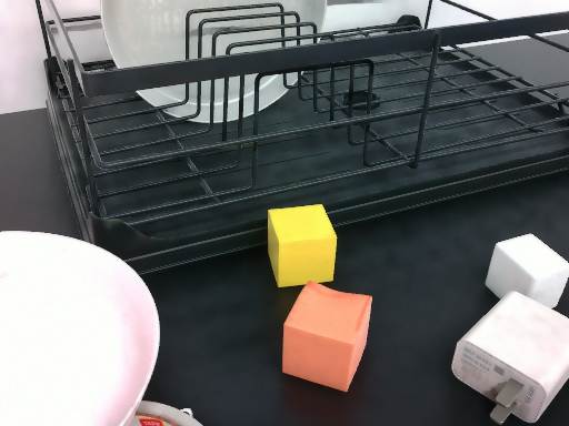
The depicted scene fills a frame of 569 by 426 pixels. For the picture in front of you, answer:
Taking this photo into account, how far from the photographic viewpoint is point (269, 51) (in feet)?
1.06

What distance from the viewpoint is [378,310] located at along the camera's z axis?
348 mm

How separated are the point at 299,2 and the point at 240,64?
0.22 meters

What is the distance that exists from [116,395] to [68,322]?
5.7 cm

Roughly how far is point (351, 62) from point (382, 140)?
0.303 feet

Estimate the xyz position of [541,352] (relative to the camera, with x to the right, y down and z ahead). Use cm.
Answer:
(12.1, 6.6, 28.6)

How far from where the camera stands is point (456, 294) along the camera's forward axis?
36.0 centimetres

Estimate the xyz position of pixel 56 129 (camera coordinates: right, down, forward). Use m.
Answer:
(-0.190, -0.070, 0.503)

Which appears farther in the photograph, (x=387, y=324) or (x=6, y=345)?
(x=387, y=324)

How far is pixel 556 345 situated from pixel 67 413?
226 millimetres

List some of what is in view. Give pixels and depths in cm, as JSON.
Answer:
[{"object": "orange cube", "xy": [325, 343], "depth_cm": 28.5}, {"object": "yellow cube", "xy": [297, 251], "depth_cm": 34.8}, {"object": "black dish rack", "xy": [260, 63], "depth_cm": 32.6}]

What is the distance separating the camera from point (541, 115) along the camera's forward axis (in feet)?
1.77

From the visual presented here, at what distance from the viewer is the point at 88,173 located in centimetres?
35.6

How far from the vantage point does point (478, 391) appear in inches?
11.78

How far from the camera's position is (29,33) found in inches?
21.59

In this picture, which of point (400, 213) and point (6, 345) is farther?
point (400, 213)

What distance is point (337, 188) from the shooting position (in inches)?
17.03

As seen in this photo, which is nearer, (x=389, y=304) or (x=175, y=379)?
(x=175, y=379)
